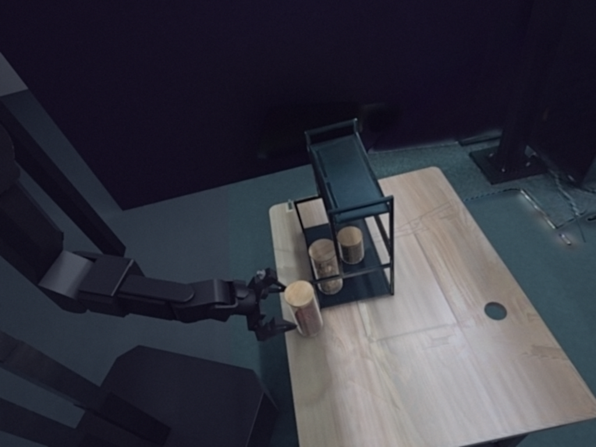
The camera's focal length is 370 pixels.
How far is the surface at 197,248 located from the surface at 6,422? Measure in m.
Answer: approx. 1.36 m
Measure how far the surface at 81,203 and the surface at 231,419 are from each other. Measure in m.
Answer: approx. 1.31 m
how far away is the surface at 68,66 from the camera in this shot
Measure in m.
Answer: approx. 1.72 m
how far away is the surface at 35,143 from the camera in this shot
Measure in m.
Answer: approx. 1.60 m
